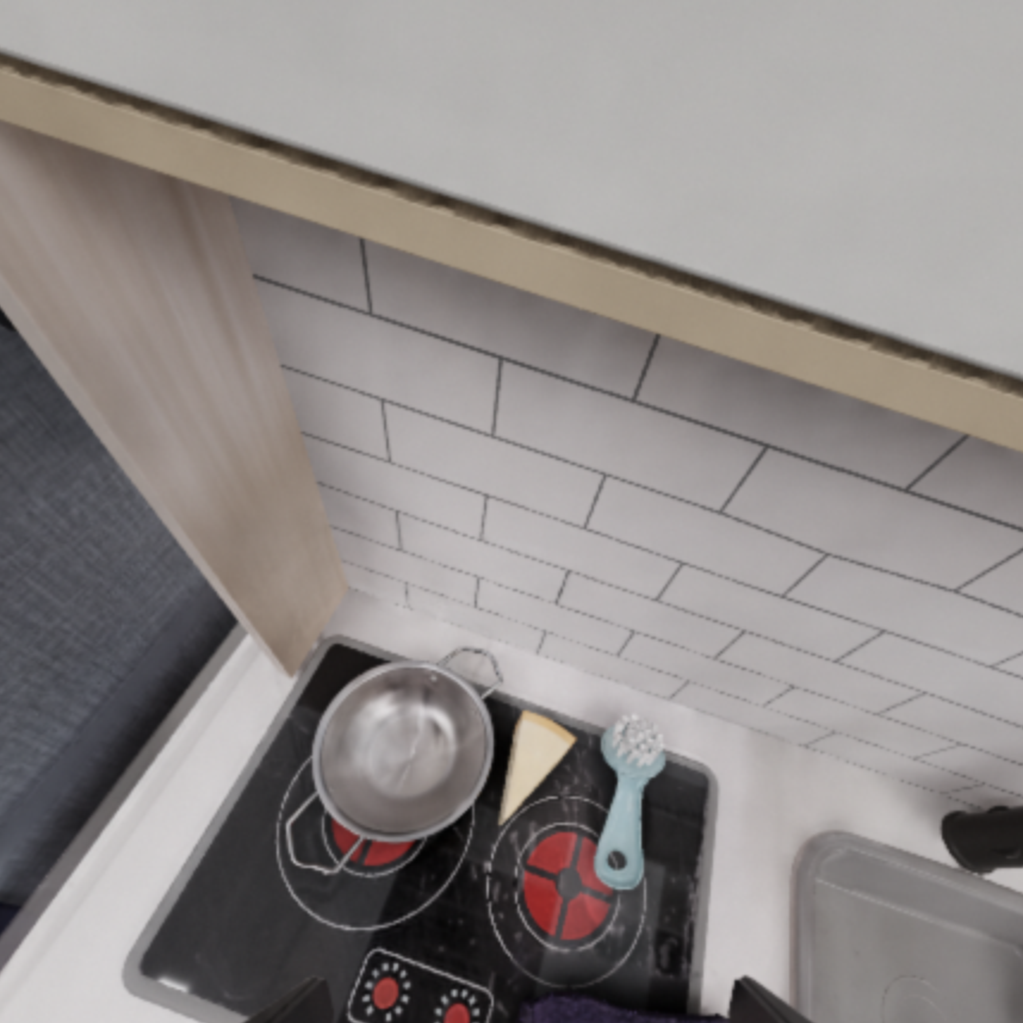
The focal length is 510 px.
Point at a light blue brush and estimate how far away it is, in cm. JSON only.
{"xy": [645, 754], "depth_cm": 30.1}
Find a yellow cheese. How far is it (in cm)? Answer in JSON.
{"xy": [532, 764], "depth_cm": 28.3}
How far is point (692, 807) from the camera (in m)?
0.319
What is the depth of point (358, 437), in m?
0.236
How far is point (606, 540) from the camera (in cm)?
24.3
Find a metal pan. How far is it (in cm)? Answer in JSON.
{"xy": [389, 749], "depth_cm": 30.8}
